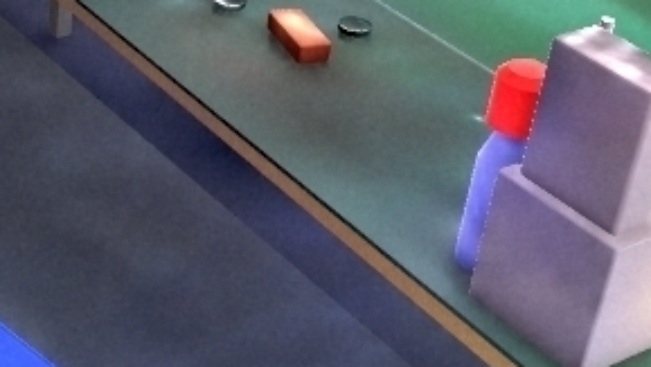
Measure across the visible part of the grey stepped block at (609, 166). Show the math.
Actual size ≈ 24.5 cm
Edge pixels: (547, 355), (648, 53)
Size in the image = sqrt((648 - 547)^2 + (355 - 53)^2) = 318 px
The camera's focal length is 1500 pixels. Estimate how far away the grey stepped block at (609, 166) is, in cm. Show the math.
Distance = focal length * actual size / size in the image = 1500 * 24.5 / 318 = 115.6 cm
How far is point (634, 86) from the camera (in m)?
1.031
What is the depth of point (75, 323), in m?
2.319
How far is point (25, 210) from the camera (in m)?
2.576
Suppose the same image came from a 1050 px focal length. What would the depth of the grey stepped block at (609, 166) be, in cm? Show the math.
Distance = focal length * actual size / size in the image = 1050 * 24.5 / 318 = 80.9 cm
